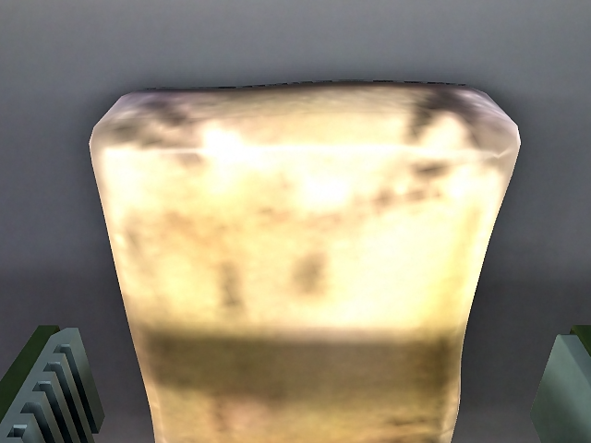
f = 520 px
Next, the distance between the spot at pixel (426, 373) and the cream block at pixel (300, 319). Give it in cm. Answer: Straight line: 3.1 cm.
What depth would a depth sensor at the camera report for the cream block at pixel (300, 319) (cm)? Answer: Its depth is about 10.6 cm.
Let me know the depth of the spot at pixel (505, 199). Give it in cm. Answer: About 12.0 cm.
Which one is closer up, the spot at pixel (492, 245) or the spot at pixel (411, 62)? Answer: The nearer one is the spot at pixel (411, 62).
How much distance lies between the spot at pixel (505, 199) and the spot at pixel (113, 159), point to point (cm)? Answer: About 8.5 cm apart.
the depth at the spot at pixel (430, 200) (cm)? Answer: I'd estimate 9.1 cm.
Report the depth value at the spot at pixel (426, 373). Give it in cm. Answer: Maybe 11.2 cm.
